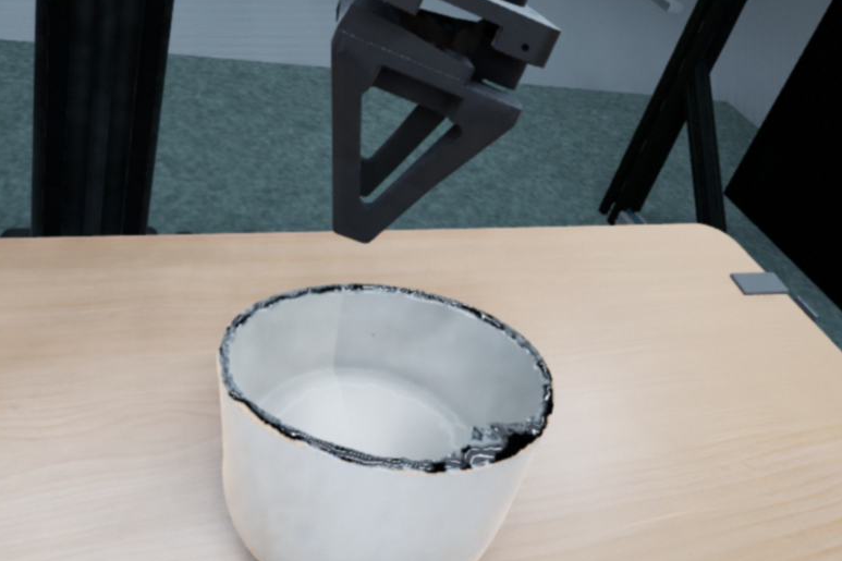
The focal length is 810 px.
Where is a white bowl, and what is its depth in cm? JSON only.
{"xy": [429, 447], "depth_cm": 36.7}
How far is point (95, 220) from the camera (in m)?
0.74
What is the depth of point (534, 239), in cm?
55.3
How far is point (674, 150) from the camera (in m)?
2.18
